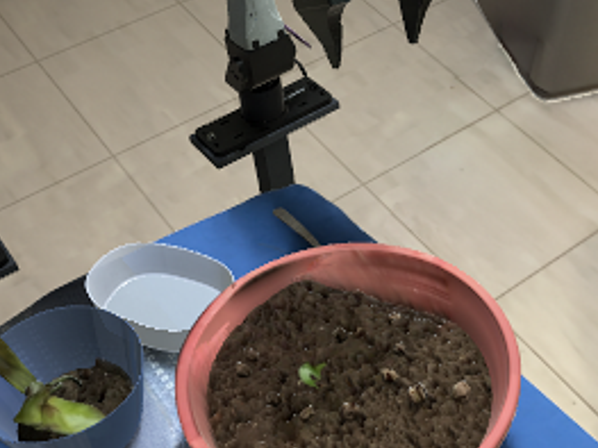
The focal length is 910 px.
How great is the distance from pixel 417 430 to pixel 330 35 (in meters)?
0.39

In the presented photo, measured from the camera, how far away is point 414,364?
0.89 m

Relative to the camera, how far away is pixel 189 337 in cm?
89.2

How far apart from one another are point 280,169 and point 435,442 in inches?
24.96

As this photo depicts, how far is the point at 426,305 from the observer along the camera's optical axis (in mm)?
957

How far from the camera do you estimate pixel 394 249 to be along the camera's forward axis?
0.95 metres

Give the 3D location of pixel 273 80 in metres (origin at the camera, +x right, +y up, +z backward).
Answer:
(-0.034, 0.201, -1.276)

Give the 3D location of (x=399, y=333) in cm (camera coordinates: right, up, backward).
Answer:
(10.3, -11.2, -92.4)

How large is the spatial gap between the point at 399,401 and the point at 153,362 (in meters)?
0.31

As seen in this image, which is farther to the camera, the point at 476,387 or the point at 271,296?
the point at 271,296

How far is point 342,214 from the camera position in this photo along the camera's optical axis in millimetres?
1176

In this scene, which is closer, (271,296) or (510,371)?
(510,371)

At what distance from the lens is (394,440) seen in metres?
0.84

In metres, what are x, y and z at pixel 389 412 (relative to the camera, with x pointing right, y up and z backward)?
(0.087, -0.179, -0.858)

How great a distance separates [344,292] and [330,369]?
0.10 metres

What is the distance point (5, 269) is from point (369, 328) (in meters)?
0.50

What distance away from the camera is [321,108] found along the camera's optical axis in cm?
133.2

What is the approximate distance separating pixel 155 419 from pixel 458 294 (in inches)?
13.71

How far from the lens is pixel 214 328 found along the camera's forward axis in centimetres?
91.8

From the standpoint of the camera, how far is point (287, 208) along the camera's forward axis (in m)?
1.20
